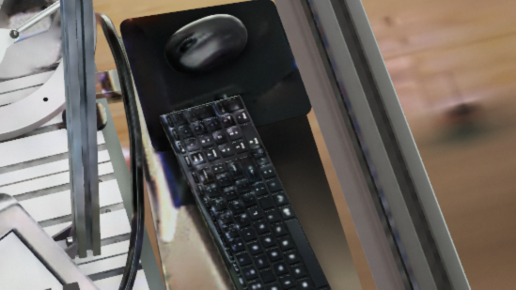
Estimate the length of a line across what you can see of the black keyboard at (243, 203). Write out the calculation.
True size ≈ 10.1 cm
Edges: (205, 221), (282, 185)
Size in pixels = √((282 - 205)² + (221 - 185)²) = 85 px
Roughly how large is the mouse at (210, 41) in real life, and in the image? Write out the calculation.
True size ≈ 10.3 cm
Edges: (166, 60), (245, 27)
Size in pixels = √((245 - 166)² + (60 - 27)²) = 86 px
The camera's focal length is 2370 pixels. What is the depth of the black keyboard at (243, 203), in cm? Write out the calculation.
Distance = focal length × true size / size in pixels = 2370 × 10.1 / 85 = 281.6 cm
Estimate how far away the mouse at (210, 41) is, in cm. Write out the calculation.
Distance = focal length × true size / size in pixels = 2370 × 10.3 / 86 = 283.8 cm
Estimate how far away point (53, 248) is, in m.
2.639
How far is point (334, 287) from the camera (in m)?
2.693
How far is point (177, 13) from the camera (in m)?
2.870
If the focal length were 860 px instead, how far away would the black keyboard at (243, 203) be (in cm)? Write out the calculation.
Distance = focal length × true size / size in pixels = 860 × 10.1 / 85 = 102.2 cm
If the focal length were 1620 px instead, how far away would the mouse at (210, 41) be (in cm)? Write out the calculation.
Distance = focal length × true size / size in pixels = 1620 × 10.3 / 86 = 194.0 cm
